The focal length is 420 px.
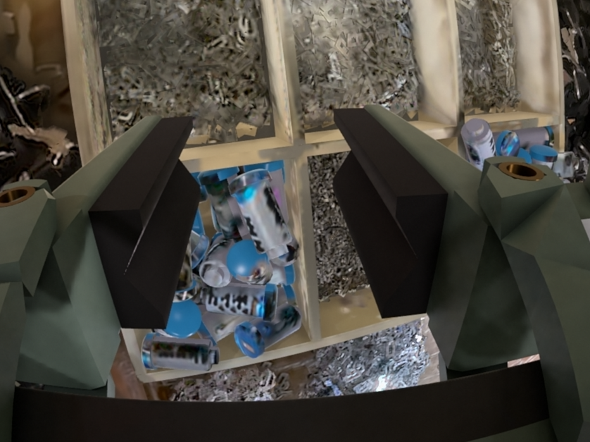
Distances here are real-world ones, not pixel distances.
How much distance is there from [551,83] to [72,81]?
0.238m

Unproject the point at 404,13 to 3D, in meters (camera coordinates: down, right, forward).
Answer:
(-0.099, 0.055, 0.181)

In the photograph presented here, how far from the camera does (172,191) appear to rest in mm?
86

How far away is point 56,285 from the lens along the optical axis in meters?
0.043

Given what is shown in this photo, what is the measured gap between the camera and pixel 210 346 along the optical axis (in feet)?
0.557

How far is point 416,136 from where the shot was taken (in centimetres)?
7.4

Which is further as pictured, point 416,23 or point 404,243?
point 416,23

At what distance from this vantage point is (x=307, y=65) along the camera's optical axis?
18.0 centimetres

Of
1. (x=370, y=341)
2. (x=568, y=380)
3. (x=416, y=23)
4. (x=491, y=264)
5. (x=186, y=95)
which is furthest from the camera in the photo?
(x=370, y=341)

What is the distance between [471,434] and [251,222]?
0.132 meters

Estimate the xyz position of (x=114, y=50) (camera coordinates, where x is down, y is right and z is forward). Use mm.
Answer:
(-71, -75, 153)

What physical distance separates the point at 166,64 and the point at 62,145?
0.188ft

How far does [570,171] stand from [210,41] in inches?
7.67

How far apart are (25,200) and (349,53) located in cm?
17.2

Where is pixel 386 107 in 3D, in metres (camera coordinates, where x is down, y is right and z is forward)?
(-0.055, 0.046, 0.197)

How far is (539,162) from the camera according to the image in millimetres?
193

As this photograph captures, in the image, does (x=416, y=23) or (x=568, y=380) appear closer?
(x=568, y=380)

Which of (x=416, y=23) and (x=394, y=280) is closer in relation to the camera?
(x=394, y=280)

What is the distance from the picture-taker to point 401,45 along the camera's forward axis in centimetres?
19.0

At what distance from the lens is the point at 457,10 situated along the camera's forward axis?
0.629 ft

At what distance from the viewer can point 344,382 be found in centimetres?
24.6

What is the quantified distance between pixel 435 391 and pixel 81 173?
0.195 feet

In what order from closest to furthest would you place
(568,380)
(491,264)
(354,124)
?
(568,380) < (491,264) < (354,124)
